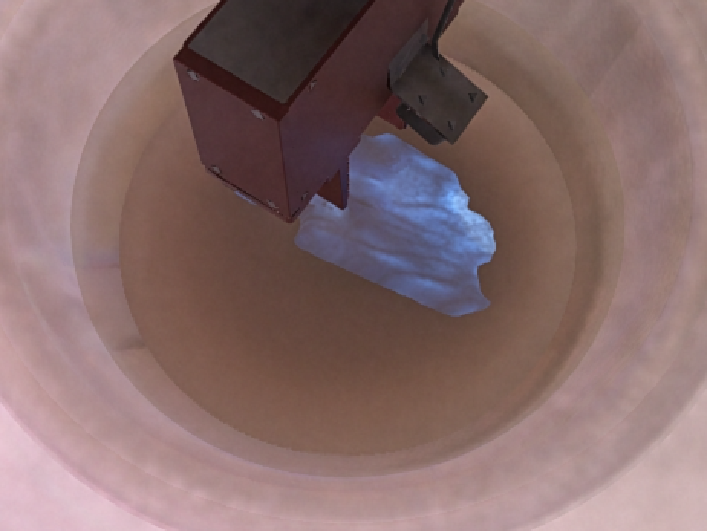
[INFO] the surface at (305, 101) to the surface at (274, 187) straight line: 5 centimeters
[INFO] more distant: the surface at (305, 101) or the surface at (631, 389): The surface at (631, 389)
[INFO] the surface at (277, 106) depth value: 34 centimeters
[INFO] shallower of the surface at (13, 358) and the surface at (337, 80): The surface at (337, 80)
[INFO] estimated depth of the surface at (533, 519): 43 centimeters
[INFO] distance camera to the surface at (274, 187): 39 centimeters
